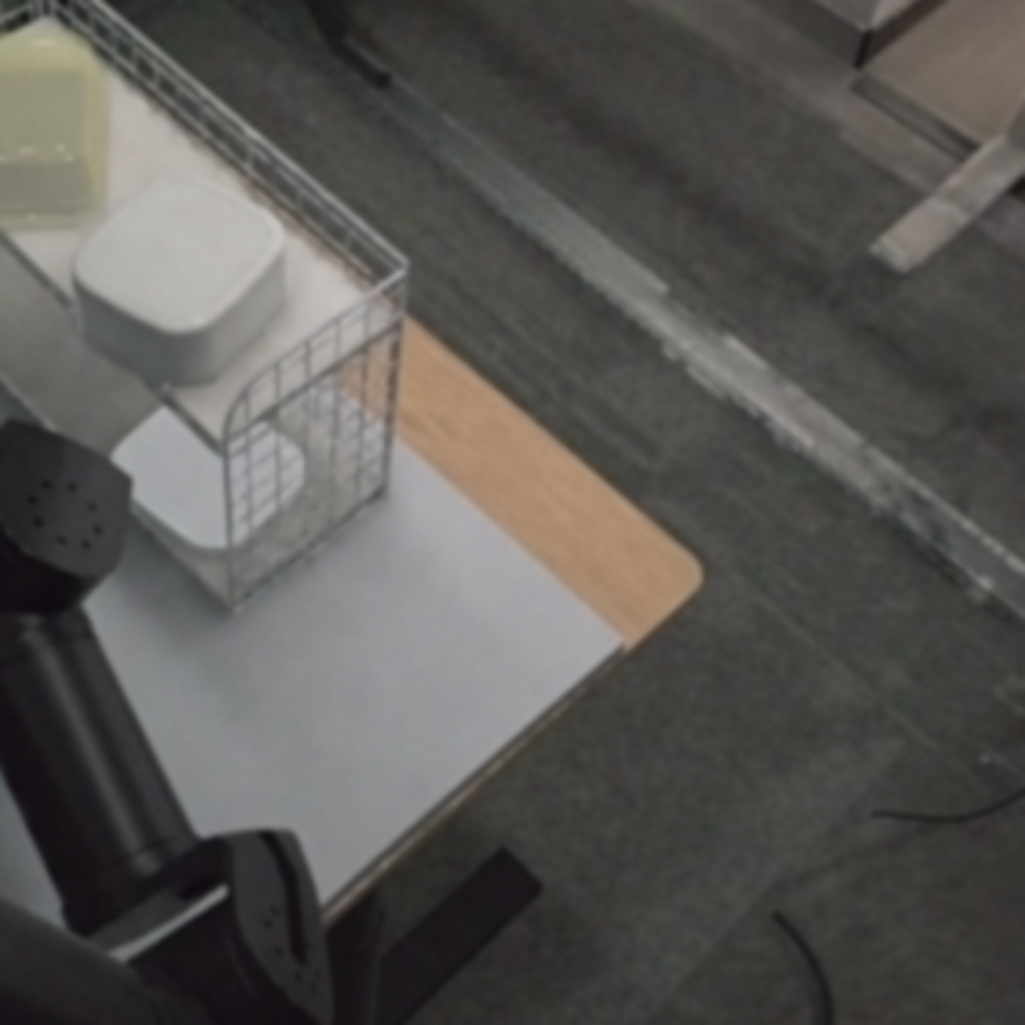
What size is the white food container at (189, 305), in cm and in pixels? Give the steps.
Actual size: about 13.8 cm
Opposite edges: (102, 359), (256, 204)
Size in the image = sqrt((256 - 102)^2 + (359 - 204)^2) = 218 px
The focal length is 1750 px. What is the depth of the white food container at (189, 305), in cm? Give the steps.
Distance = focal length * actual size / size in the image = 1750 * 13.8 / 218 = 110.8 cm
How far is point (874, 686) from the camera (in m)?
1.955
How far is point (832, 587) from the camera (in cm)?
203.3
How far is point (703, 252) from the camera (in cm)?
234.9
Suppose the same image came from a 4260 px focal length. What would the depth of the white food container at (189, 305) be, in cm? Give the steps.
Distance = focal length * actual size / size in the image = 4260 * 13.8 / 218 = 269.7 cm
